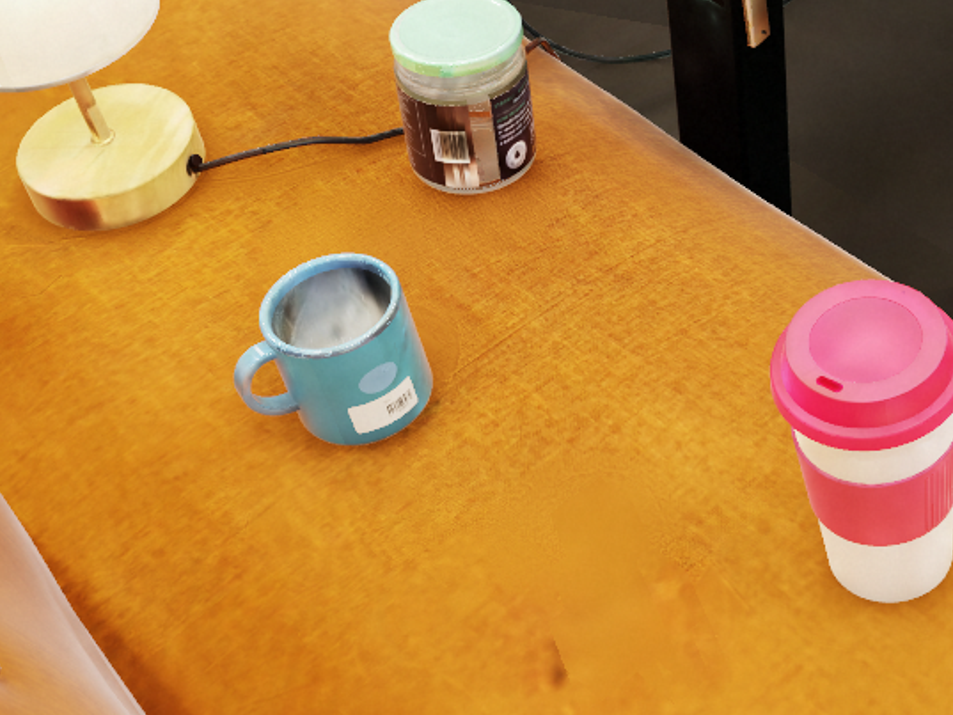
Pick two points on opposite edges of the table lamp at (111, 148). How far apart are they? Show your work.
Real size ≈ 12.1 cm
Endpoints: (26, 191), (189, 110)
Size in pixels = √((189 - 26)² + (191 - 110)²) = 182 px
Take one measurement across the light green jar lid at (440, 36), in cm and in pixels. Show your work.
Real size ≈ 8.4 cm
Endpoints: (390, 45), (521, 23)
Size in pixels = √((521 - 390)² + (45 - 23)²) = 133 px
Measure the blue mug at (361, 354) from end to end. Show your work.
Real size ≈ 11.1 cm
Endpoints: (259, 312), (432, 383)
Size in pixels = √((432 - 259)² + (383 - 312)²) = 187 px
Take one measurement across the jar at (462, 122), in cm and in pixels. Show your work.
Real size ≈ 8.5 cm
Endpoints: (405, 129), (533, 115)
Size in pixels = √((533 - 405)² + (129 - 115)²) = 129 px
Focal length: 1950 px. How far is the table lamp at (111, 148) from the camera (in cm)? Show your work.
Distance = focal length × real size / size in pixels = 1950 × 12.1 / 182 = 129.6 cm
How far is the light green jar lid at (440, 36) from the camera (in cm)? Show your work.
Distance = focal length × real size / size in pixels = 1950 × 8.4 / 133 = 123.2 cm
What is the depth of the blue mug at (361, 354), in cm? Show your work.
Distance = focal length × real size / size in pixels = 1950 × 11.1 / 187 = 115.7 cm
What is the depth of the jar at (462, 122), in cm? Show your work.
Distance = focal length × real size / size in pixels = 1950 × 8.5 / 129 = 128.5 cm
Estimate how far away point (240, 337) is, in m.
1.231
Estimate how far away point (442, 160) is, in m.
1.278
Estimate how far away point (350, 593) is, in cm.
108.5
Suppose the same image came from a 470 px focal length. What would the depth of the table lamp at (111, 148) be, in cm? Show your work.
Distance = focal length × real size / size in pixels = 470 × 12.1 / 182 = 31.2 cm
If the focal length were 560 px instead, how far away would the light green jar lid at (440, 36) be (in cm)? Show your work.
Distance = focal length × real size / size in pixels = 560 × 8.4 / 133 = 35.4 cm
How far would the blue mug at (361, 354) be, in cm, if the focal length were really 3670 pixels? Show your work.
Distance = focal length × real size / size in pixels = 3670 × 11.1 / 187 = 217.8 cm
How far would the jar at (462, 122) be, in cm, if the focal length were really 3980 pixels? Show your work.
Distance = focal length × real size / size in pixels = 3980 × 8.5 / 129 = 262.2 cm
